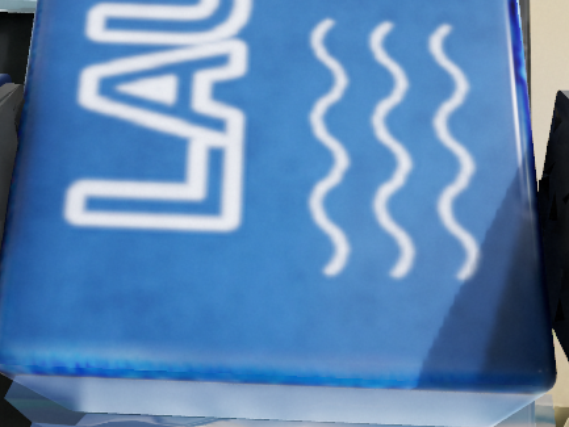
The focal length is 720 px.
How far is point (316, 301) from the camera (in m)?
0.078
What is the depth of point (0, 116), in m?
0.080
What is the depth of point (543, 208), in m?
0.089
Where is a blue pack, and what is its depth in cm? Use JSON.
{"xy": [205, 233], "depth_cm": 8.0}
